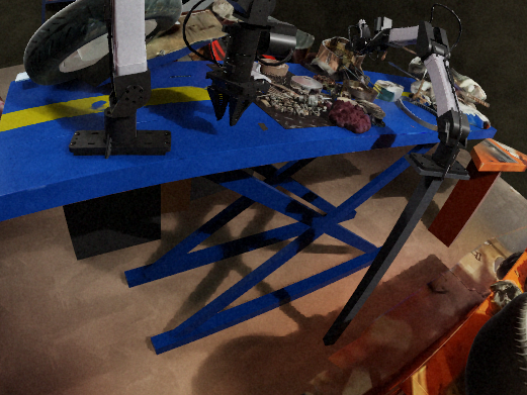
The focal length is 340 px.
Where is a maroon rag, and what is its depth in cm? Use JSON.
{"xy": [346, 118], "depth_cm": 86.6}
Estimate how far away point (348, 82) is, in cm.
118.7
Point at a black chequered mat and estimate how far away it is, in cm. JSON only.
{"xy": [301, 122], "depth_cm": 84.0}
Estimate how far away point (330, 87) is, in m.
1.14
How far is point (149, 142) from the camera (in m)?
0.58
